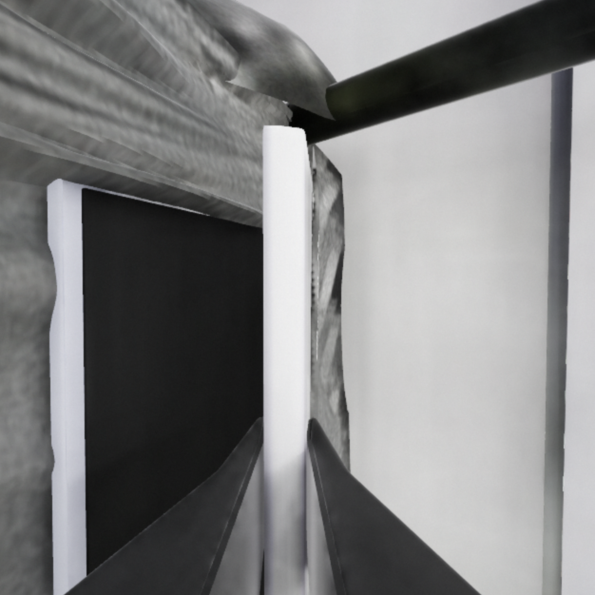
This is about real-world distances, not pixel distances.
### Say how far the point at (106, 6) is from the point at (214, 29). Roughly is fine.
They're about 6 cm apart.

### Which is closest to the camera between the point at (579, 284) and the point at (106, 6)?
That would be the point at (106, 6).

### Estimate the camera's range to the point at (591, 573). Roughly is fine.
It's 21 cm away.

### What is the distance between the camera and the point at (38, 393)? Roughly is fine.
The point at (38, 393) sits about 10 cm away.

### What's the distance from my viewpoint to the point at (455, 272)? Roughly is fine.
Roughly 23 cm.

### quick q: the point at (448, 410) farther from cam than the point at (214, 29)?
yes

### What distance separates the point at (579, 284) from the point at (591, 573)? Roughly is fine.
That's roughly 16 cm.

